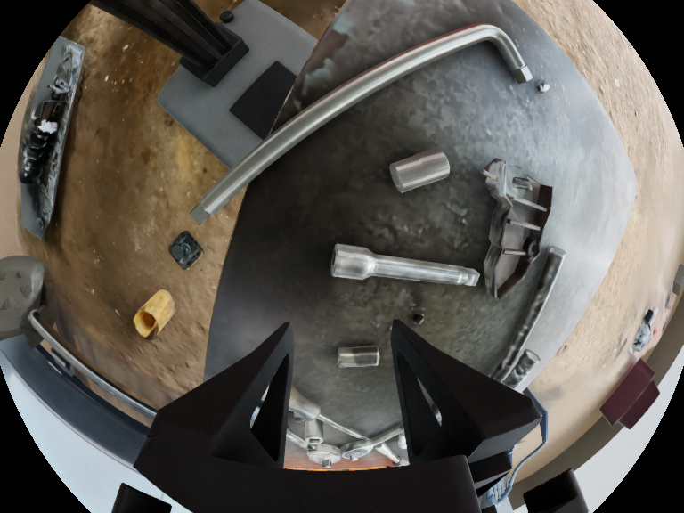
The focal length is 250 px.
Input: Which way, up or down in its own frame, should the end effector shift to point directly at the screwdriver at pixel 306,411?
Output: Down.
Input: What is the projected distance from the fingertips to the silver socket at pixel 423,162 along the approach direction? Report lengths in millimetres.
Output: 75 millimetres.
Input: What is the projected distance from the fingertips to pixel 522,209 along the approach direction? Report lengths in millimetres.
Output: 84 millimetres.
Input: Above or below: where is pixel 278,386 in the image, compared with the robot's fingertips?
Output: Below.
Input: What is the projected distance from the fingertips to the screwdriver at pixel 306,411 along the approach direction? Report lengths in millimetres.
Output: 48 millimetres.
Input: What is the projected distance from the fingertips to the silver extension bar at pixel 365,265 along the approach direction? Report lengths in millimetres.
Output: 65 millimetres.
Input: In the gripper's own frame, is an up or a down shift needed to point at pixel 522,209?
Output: Up.
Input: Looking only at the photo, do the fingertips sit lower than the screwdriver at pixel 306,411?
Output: No.
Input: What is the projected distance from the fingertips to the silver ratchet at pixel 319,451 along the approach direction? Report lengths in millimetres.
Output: 44 millimetres.
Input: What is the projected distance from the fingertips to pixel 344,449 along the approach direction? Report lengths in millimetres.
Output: 53 millimetres.
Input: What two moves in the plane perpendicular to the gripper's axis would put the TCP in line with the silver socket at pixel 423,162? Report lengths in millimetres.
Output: 56 millimetres to the right / 72 millimetres up.
